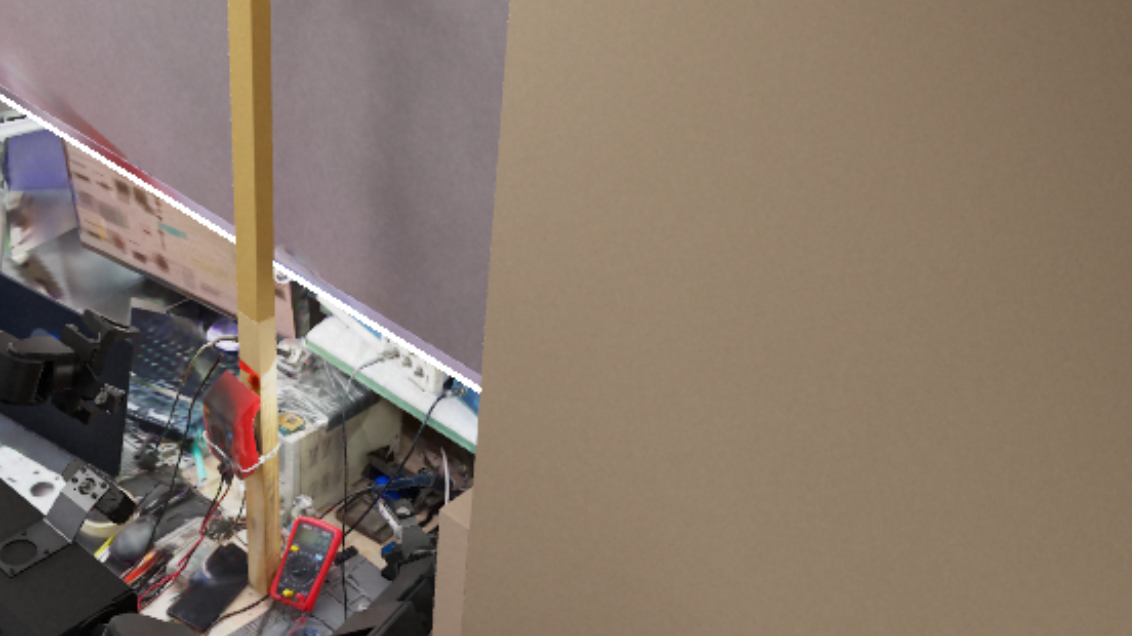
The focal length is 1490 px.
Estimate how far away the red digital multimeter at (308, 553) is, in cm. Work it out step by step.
Physical size ≈ 13.2 cm
Endpoints: (287, 604), (322, 521)
Apparent size = √((322 − 287)² + (604 − 521)²) = 90 px
Depth = focal length × physical size / apparent size = 1490 × 13.2 / 90 = 218.5 cm
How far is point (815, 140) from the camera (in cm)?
100.7
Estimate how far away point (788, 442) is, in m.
1.123
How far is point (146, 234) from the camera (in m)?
2.703
